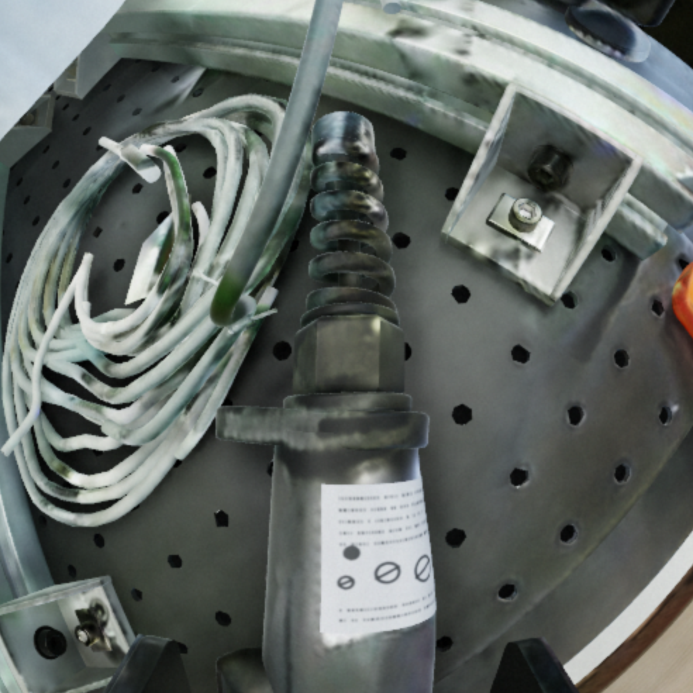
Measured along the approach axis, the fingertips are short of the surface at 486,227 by 5 cm.
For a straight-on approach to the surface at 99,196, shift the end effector 10 cm left and 13 cm up.
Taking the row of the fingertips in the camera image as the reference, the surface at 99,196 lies above it.
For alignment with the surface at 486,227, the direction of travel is right.
